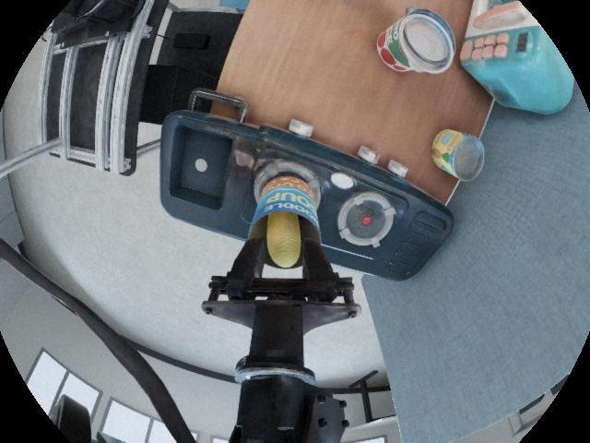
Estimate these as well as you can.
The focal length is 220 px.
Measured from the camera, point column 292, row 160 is 0.231 m away.
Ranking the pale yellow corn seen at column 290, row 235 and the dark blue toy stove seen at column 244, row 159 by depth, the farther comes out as the dark blue toy stove.
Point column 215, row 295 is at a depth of 0.130 m.
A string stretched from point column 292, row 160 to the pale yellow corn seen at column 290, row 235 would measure 0.089 m.
